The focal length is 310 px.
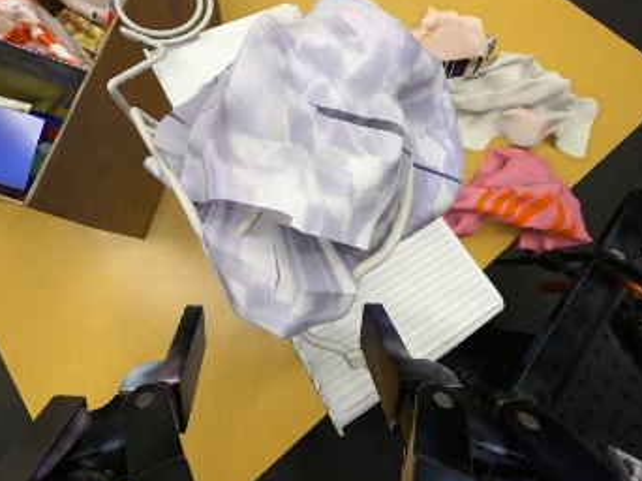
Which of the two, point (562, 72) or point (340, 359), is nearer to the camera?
point (340, 359)

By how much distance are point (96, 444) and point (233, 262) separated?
7.8 cm

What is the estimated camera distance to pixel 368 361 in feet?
0.434

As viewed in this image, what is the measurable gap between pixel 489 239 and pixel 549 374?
199mm

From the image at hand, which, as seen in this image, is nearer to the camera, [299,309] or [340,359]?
[299,309]

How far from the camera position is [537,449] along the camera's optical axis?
0.089m

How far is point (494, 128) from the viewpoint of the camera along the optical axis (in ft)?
2.003

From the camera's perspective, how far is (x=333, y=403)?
23.8 cm

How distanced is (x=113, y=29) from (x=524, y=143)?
665 mm

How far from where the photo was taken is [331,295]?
0.480ft

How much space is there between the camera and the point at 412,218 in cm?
17.9

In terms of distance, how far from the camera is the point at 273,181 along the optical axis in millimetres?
132

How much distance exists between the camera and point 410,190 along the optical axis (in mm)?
169

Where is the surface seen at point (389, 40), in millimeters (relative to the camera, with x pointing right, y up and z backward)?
(32, 98, -148)

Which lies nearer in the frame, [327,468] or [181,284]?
[181,284]

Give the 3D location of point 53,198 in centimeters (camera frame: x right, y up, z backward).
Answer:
(-27.0, 4.1, -26.4)

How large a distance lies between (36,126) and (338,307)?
0.356m
